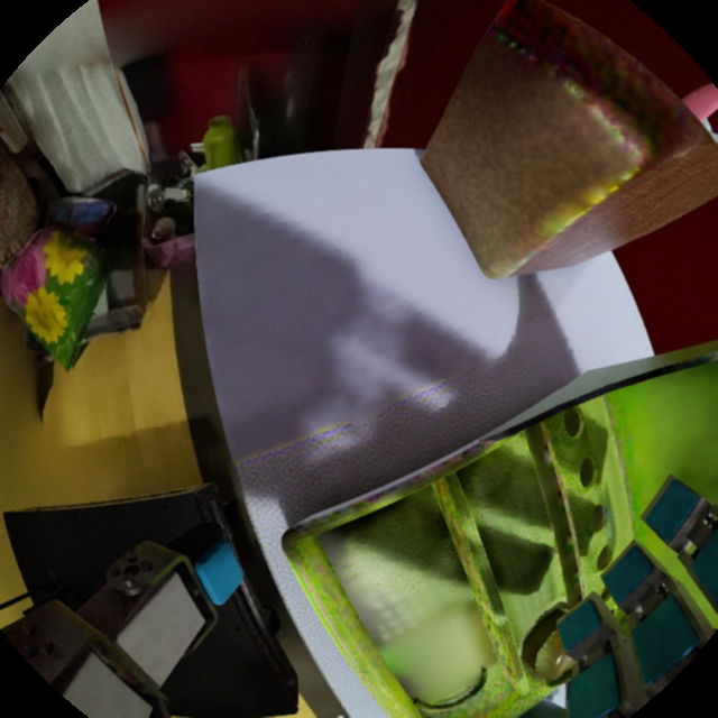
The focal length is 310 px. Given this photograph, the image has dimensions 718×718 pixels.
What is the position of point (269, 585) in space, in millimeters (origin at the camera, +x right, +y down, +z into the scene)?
(-254, 644, 693)

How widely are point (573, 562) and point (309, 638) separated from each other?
0.161 m

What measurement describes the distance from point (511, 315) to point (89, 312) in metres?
1.046

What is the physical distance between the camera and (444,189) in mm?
178

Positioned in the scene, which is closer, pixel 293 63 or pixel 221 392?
pixel 221 392

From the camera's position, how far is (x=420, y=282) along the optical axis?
0.537 feet

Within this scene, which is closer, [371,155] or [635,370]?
[635,370]

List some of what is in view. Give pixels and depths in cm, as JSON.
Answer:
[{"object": "brown holder", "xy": [519, 118], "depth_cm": 9.9}]

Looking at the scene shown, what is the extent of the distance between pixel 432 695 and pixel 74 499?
1.129m

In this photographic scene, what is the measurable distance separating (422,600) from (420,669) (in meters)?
0.050

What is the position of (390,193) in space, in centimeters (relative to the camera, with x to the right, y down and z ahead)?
(2.1, -10.6, 17.8)

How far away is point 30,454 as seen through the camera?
2.006ft

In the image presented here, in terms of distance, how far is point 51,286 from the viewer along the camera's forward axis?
1.939 ft

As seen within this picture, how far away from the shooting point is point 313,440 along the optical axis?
0.439 ft

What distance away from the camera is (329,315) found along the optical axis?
0.150 m

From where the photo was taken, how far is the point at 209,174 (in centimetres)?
16.2

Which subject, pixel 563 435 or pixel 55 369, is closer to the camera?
pixel 563 435

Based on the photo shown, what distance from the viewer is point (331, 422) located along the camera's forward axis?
0.137 m
